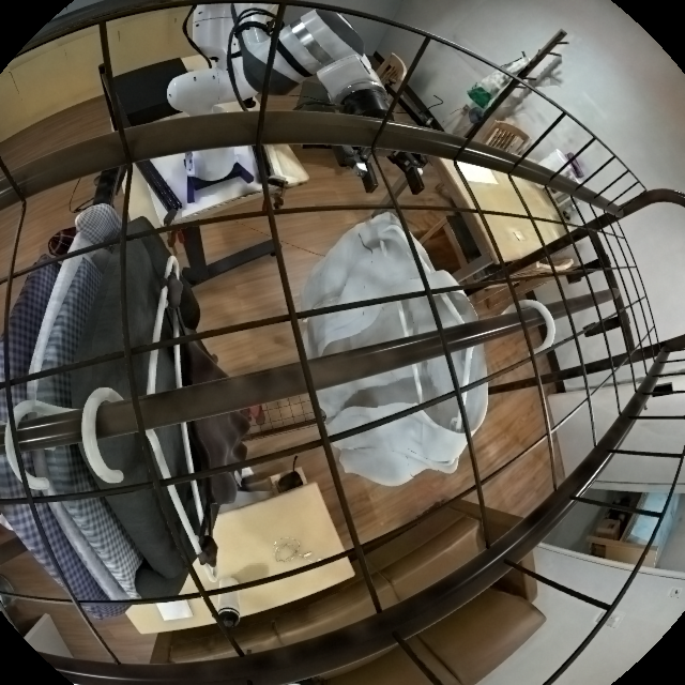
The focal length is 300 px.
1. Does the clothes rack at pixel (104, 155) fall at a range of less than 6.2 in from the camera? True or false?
true
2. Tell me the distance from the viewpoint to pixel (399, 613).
3.1 in, roughly.
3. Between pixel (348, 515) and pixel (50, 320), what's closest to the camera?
The nearer one is pixel (348, 515).
